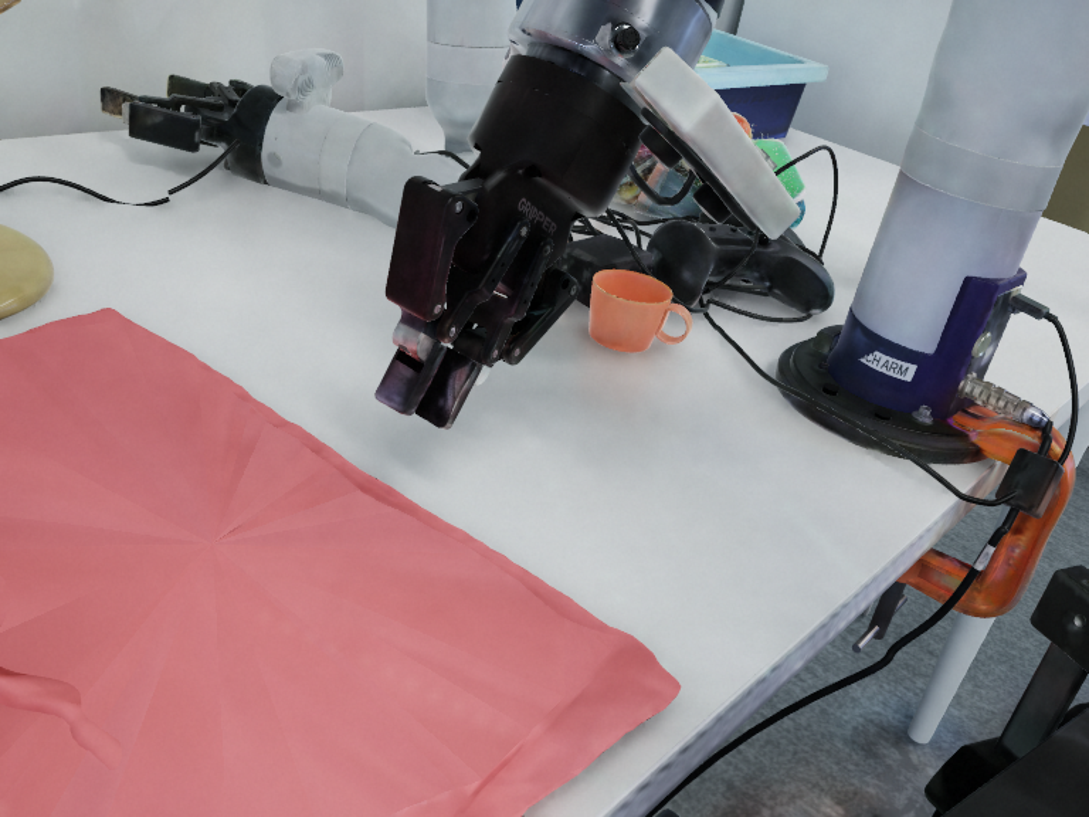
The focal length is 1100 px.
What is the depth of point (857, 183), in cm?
134.7
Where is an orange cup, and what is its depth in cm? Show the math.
Pixel: (614, 326)
Edges: (590, 309), (690, 314)
Size in the image = √((690 − 590)² + (314 − 309)²) = 100 px
Real size ≈ 7.0 cm
Depth = focal length × real size / size in the image = 1100 × 7.0 / 100 = 77.0 cm
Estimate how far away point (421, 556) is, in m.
0.502
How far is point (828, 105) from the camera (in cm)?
160.6
